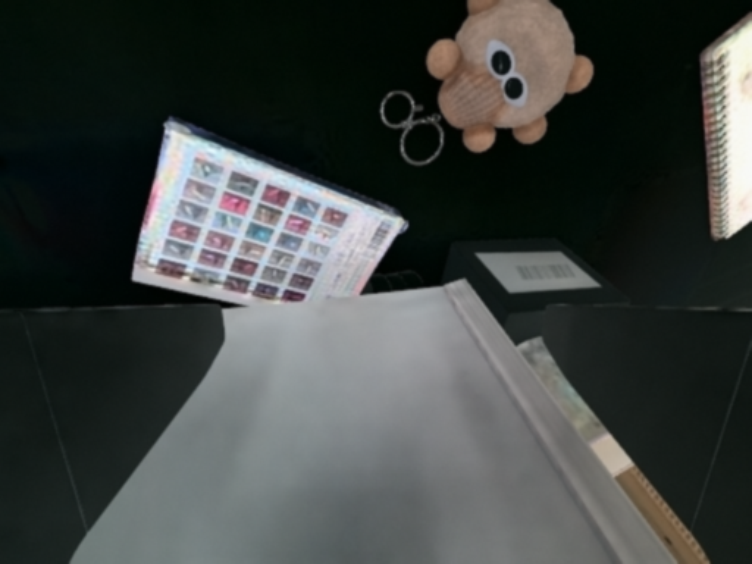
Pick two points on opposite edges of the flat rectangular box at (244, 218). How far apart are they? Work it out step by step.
True span ≈ 14.6 cm
Endpoints: (149, 198), (386, 250)
Span in the image = √((386 − 149)² + (250 − 198)²) = 243 px
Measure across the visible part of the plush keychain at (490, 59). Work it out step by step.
True span ≈ 6.3 cm
Endpoints: (458, 31), (549, 110)
Span in the image = √((549 − 458)² + (110 − 31)²) = 121 px
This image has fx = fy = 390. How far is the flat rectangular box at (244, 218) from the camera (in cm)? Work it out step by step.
Distance from the camera = focal length × true span / span in the image = 390 × 14.6 / 243 = 23.4 cm
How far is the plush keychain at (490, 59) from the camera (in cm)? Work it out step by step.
Distance from the camera = focal length × true span / span in the image = 390 × 6.3 / 121 = 20.3 cm
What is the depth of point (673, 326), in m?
0.06
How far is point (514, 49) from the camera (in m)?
0.19
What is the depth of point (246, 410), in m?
0.17
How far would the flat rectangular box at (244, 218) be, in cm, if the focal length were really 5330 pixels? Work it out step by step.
Distance from the camera = focal length × true span / span in the image = 5330 × 14.6 / 243 = 320.2 cm
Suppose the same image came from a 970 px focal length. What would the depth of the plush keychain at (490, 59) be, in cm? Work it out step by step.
Distance from the camera = focal length × true span / span in the image = 970 × 6.3 / 121 = 50.5 cm
